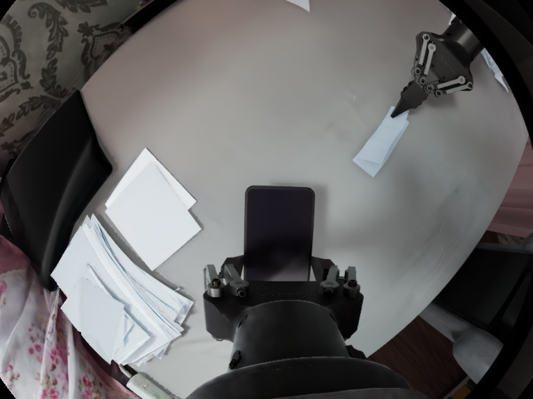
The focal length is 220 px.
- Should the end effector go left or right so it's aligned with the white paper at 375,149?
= right
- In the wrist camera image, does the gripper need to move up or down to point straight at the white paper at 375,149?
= up
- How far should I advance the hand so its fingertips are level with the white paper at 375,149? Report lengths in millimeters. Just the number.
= 15
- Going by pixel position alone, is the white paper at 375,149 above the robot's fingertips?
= yes
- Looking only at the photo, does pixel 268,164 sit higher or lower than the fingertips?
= higher
